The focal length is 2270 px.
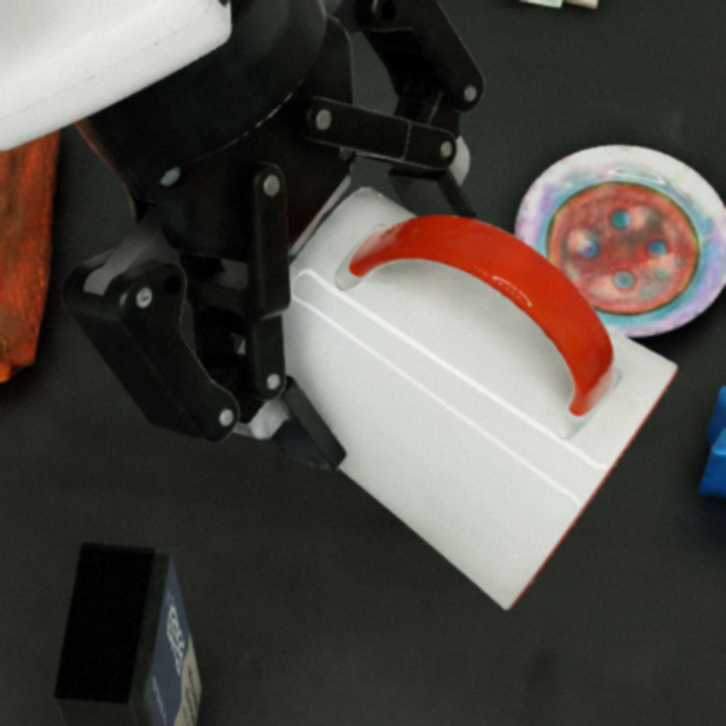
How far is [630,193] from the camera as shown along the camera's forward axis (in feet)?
3.033

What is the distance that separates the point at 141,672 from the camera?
2.317 ft

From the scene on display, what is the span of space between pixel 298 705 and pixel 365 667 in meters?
0.029

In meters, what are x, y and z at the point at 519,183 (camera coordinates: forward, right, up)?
(0.934, 0.065, 0.074)

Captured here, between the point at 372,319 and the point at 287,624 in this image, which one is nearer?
the point at 372,319

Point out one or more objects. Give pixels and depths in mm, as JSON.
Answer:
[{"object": "black box", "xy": [126, 626], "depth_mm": 714}]

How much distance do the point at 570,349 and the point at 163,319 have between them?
0.112 m

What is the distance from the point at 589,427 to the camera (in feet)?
2.117

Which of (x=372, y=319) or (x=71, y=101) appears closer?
(x=71, y=101)

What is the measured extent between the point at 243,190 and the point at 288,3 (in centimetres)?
5.8

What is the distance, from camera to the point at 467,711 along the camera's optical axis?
83.2cm

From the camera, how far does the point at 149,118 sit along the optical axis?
0.584 metres

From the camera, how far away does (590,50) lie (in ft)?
3.160

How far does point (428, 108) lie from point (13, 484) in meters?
0.278

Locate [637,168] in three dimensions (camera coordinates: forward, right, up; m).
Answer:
(0.926, 0.112, 0.080)

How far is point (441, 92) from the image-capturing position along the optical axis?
26.67 inches

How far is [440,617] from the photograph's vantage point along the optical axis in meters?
0.848

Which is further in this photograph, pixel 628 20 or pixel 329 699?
pixel 628 20
